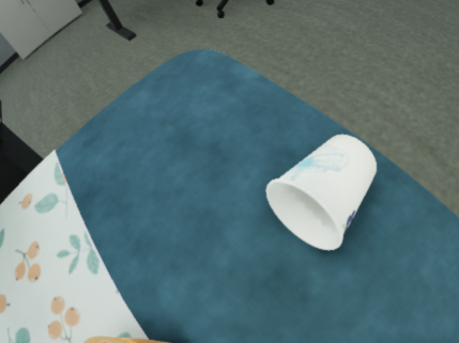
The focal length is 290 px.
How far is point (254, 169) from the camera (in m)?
0.265
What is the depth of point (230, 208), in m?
0.253
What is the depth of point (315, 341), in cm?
18.7
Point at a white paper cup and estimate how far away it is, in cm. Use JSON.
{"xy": [334, 193], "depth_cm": 17.4}
